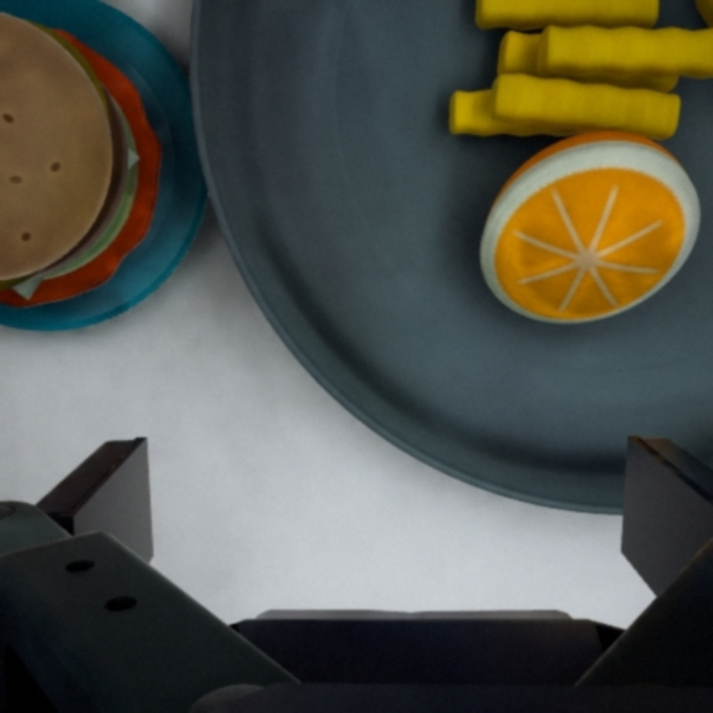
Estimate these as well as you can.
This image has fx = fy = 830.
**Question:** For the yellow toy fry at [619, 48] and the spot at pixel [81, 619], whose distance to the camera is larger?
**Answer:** The yellow toy fry at [619, 48] is deeper.

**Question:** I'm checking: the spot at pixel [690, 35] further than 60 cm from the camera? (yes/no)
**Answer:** no

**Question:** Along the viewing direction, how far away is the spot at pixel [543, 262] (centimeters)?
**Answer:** 22.6 cm from the camera.

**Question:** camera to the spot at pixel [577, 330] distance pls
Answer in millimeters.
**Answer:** The spot at pixel [577, 330] sits about 262 mm away.

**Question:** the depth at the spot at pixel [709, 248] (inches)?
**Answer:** It's roughly 10.2 in from the lens.

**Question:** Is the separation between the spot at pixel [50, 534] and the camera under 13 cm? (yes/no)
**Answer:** yes

